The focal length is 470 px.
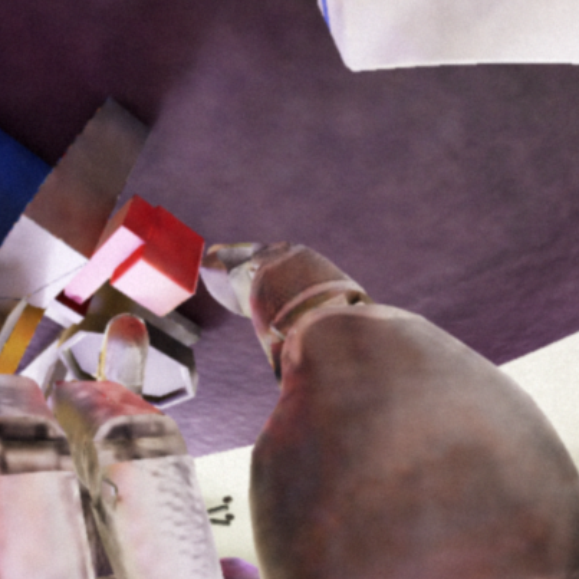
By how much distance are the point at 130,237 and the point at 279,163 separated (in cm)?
9.2

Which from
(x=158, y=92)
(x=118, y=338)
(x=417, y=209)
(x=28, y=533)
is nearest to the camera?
(x=28, y=533)

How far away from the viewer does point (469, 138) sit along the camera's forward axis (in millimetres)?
188

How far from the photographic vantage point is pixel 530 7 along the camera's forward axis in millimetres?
82

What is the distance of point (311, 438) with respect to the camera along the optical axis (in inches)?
2.10

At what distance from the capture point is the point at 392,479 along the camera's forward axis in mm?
45

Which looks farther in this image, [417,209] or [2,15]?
[417,209]

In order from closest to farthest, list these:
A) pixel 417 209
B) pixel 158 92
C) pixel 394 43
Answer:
pixel 394 43
pixel 158 92
pixel 417 209

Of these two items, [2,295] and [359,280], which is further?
[359,280]

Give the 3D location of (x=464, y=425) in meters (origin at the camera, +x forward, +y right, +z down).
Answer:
(0.047, 0.019, 0.015)

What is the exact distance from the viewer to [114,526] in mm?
54

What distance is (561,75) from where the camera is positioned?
0.536 ft

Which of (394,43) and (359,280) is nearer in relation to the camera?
(394,43)

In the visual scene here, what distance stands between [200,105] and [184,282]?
0.085 meters

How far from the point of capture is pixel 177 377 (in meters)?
0.250

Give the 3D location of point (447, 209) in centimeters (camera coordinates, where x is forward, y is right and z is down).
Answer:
(21.5, 7.7, -3.8)

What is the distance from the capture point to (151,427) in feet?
0.222

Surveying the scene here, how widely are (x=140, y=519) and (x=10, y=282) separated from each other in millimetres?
108

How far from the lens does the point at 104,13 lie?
14.5 centimetres

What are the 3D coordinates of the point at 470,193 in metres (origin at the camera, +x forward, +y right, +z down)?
(0.208, 0.087, -0.044)

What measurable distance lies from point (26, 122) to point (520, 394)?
0.210 m

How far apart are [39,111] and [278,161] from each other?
10.9 cm

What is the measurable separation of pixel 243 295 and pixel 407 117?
11.5 cm
